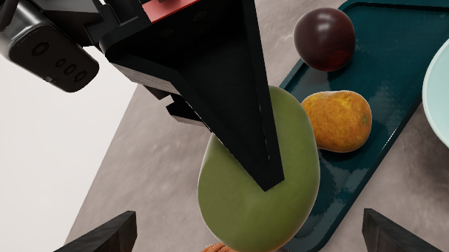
[request] For alignment with the dark red fruit @ (319, 35), how much vertical motion in the tool frame does the gripper need?
[reply] Up: 0.057 meters.
[request] alignment move for pixel (237, 162)?
[reply] Left: 0.007 meters, up: 0.011 meters.
[request] How far do I need to slide sideways to line up with the dark red fruit @ (319, 35)?
[reply] Right: 0.060 meters.
